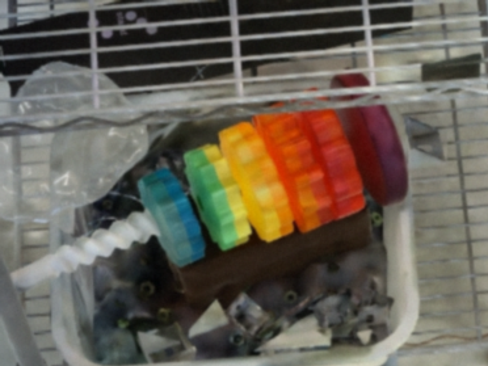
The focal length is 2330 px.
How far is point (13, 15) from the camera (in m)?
1.942
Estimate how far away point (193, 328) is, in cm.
232.5
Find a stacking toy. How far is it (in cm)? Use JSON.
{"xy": [327, 162], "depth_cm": 228.6}
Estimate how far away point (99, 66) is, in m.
2.479
